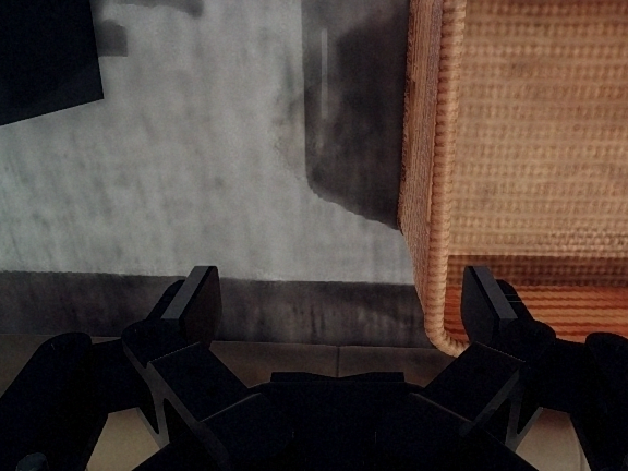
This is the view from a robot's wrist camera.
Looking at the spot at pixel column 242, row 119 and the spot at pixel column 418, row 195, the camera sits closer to the spot at pixel column 418, row 195.
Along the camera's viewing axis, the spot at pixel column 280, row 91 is 56.4cm out.
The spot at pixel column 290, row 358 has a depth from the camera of 59.0cm.
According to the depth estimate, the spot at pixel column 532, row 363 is 11.4cm from the camera.
